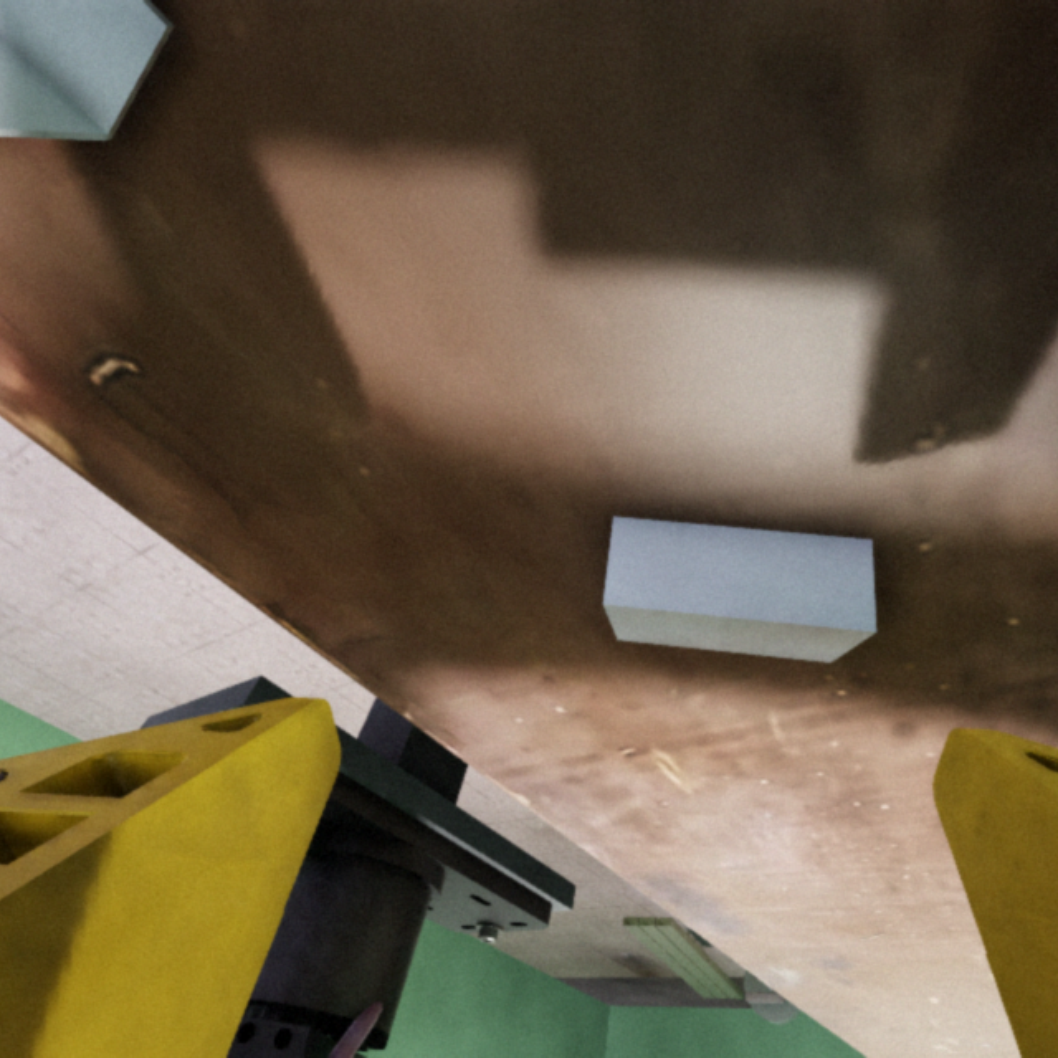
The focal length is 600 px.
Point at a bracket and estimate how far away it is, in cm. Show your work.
Pixel: (660, 581)
Edges: (606, 579), (874, 603)
Apparent size = sqrt((874 - 606)**2 + (603 - 579)**2) = 269 px
Real size ~ 5.5 cm
Depth = focal length * real size / apparent size = 600 * 5.5 / 269 = 12.3 cm
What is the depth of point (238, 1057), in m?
0.19
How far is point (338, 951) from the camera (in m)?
0.23
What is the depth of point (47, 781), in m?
0.07
